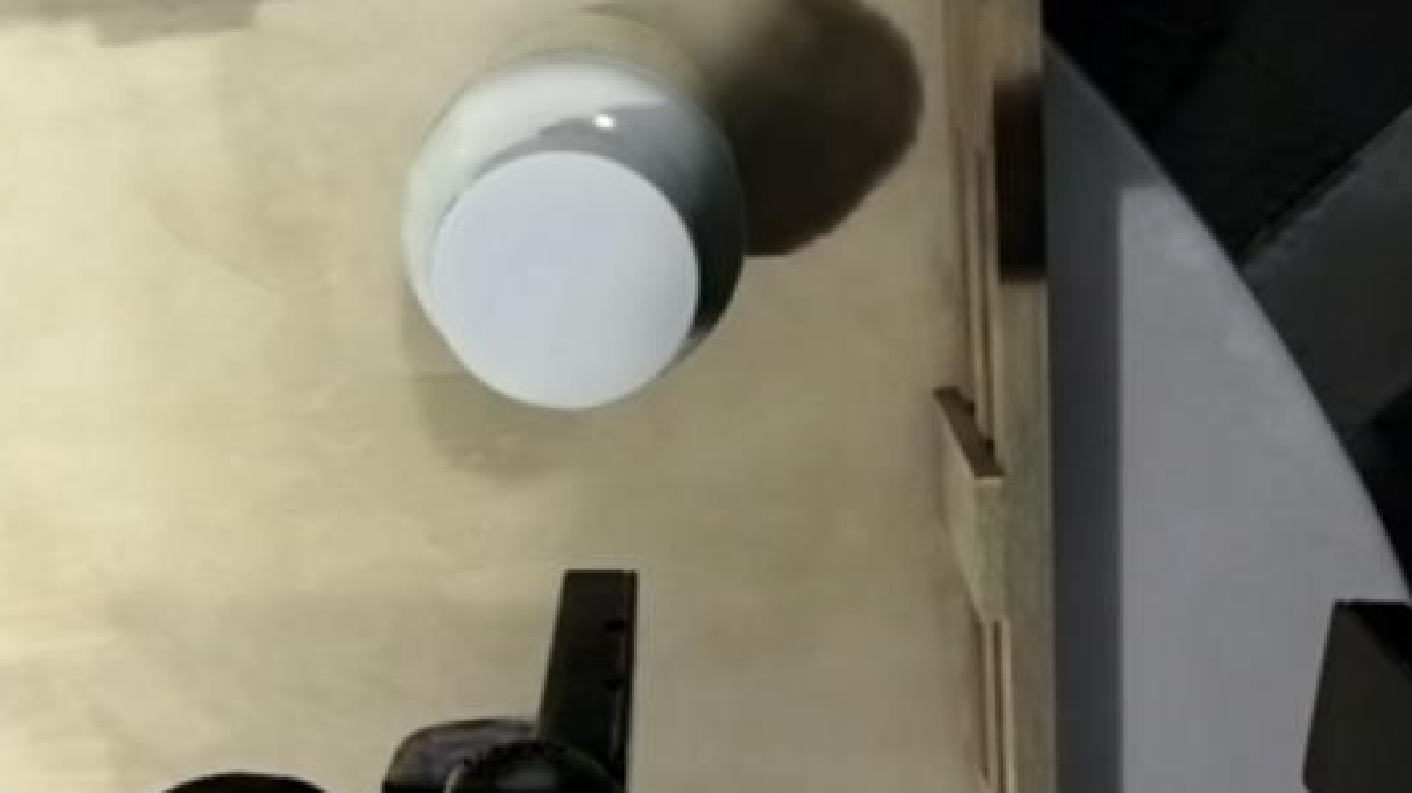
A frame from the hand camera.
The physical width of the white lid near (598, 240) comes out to 3.9 centimetres.
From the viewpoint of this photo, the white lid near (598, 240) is 23.3 centimetres away.
